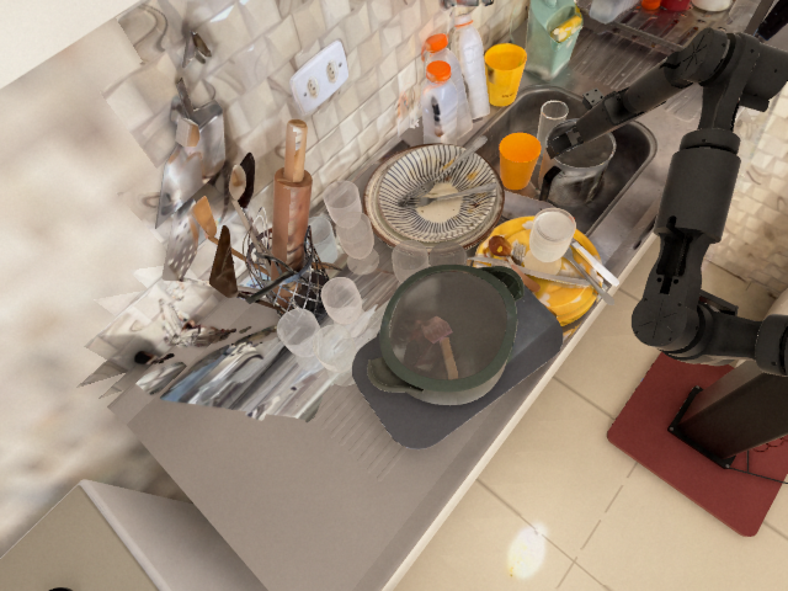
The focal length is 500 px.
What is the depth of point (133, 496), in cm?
100.5
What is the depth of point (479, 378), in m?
0.680
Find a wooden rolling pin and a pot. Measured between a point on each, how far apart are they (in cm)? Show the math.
Wooden rolling pin: pixel (292, 181), depth ≈ 71.9 cm
Pot: pixel (472, 336), depth ≈ 70.9 cm
Offset across the image ≈ 34.2 cm
Depth offset = 71.9 - 70.9 = 1.0 cm
Distance = √(offset across the image² + depth offset²) = √(34.2² + 1.0²) = 34.2 cm
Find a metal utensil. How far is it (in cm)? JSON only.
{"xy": [196, 166], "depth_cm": 73.4}
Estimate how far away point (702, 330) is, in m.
0.570
